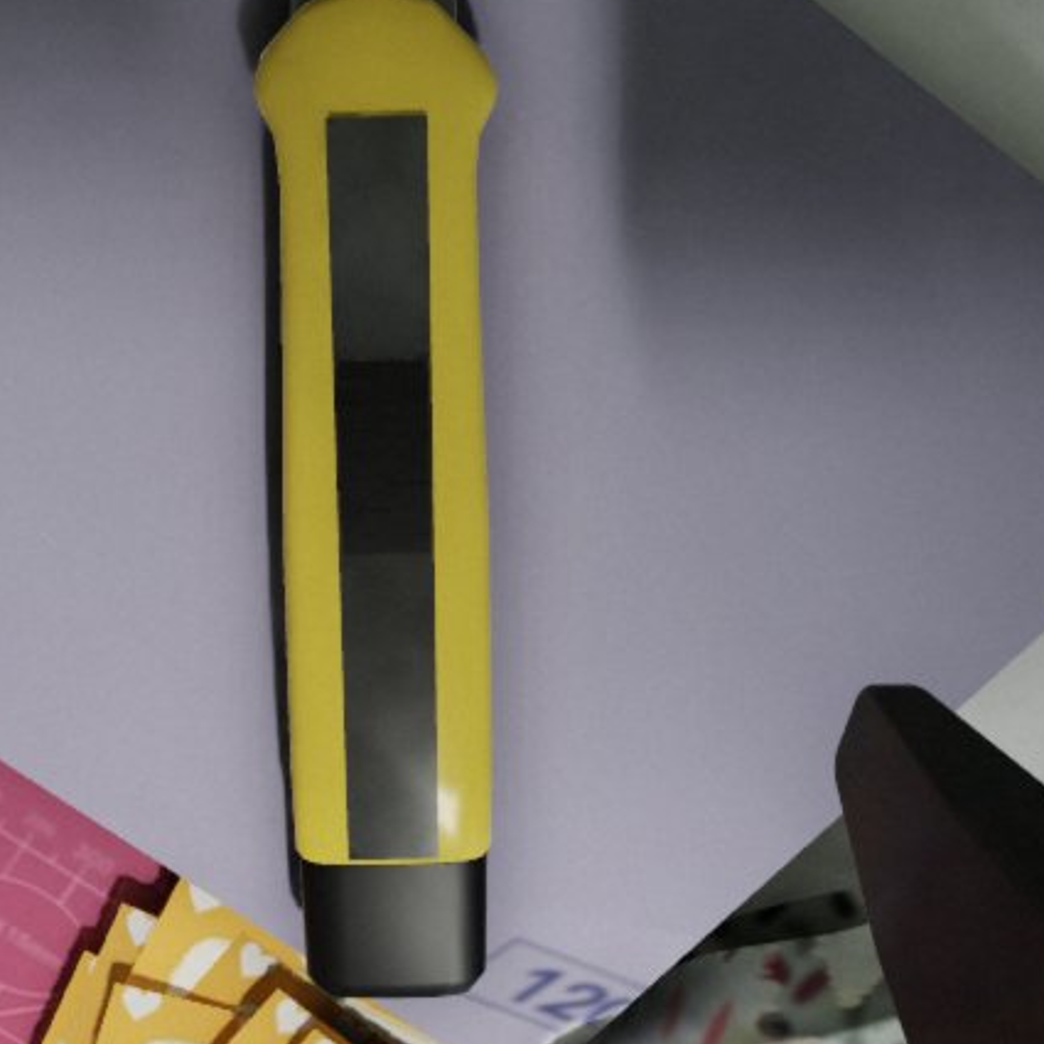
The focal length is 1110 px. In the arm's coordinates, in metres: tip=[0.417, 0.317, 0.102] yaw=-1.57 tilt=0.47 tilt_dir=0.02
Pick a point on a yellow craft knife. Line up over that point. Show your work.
Yellow craft knife: at (399, 77)
Going straight down, the gripper lands at: (364, 601)
Offset right in the image ≈ 0.003 m
Offset up in the image ≈ 0.058 m
Image right, in the arm's axes = (cos(yaw), sin(yaw)) = (cos(-1.57), sin(-1.57)) = (0.001, -1.000)
Image up, in the arm's axes = (-sin(yaw), cos(yaw)) = (1.000, 0.001)
Move = offset right × image right + offset up × image up = 0.003 × (0.001, -1.000) + 0.058 × (1.000, 0.001) = (0.058, -0.003) m
Target = tip + move = (0.417, 0.317) + (0.058, -0.003) = (0.475, 0.314) m
Length of the move = √(0.058² + (-0.003)²) = 0.058 m
Lined up before the move (within 0.02 m)? 0.058 ≥ 0.02, so no
